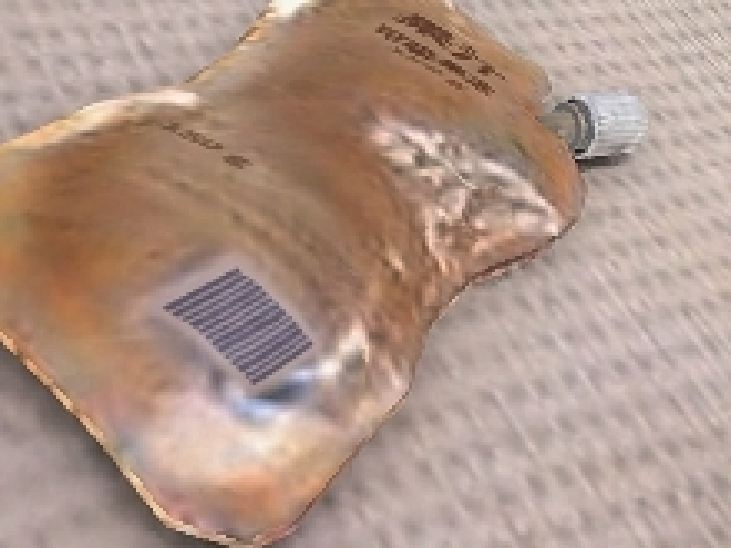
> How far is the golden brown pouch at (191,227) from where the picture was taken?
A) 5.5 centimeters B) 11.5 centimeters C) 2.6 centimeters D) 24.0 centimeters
D
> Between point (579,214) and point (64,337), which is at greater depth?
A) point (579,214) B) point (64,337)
A
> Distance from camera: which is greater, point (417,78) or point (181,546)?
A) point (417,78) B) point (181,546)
A
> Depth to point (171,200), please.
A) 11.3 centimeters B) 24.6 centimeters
B
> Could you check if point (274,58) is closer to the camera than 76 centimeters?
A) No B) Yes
B
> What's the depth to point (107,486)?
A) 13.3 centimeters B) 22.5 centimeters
B
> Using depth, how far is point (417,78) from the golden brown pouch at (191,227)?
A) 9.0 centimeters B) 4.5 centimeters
A
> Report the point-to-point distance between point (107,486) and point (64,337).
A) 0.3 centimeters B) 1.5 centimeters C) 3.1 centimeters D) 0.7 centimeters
C
